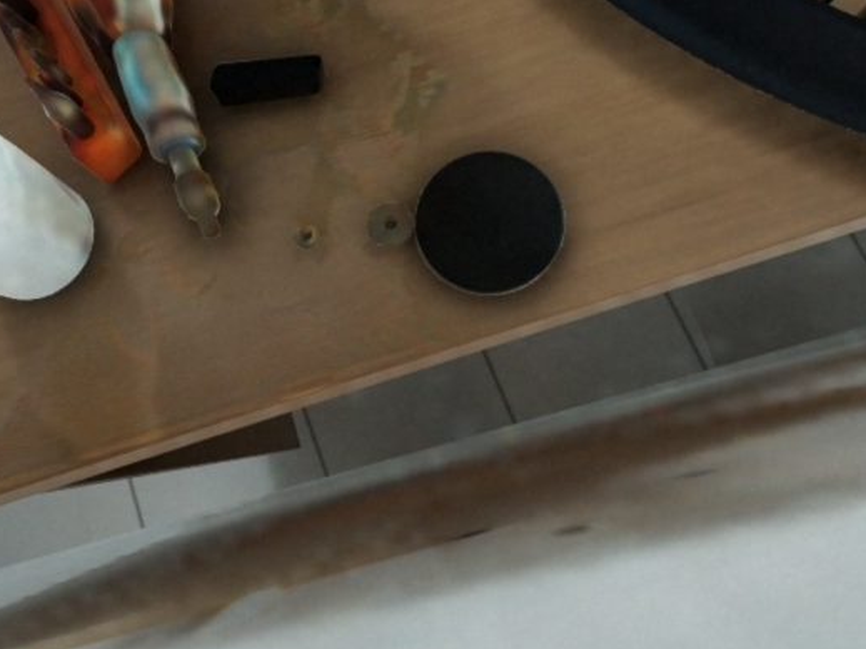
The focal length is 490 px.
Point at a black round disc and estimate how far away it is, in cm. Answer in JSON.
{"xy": [469, 202], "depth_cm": 13.0}
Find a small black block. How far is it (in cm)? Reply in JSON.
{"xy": [286, 70], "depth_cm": 13.8}
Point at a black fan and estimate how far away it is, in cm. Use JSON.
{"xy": [730, 29], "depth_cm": 12.1}
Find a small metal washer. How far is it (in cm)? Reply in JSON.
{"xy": [379, 236], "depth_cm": 13.5}
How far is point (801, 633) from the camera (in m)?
0.061
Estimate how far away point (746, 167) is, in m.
0.133
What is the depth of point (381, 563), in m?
0.155
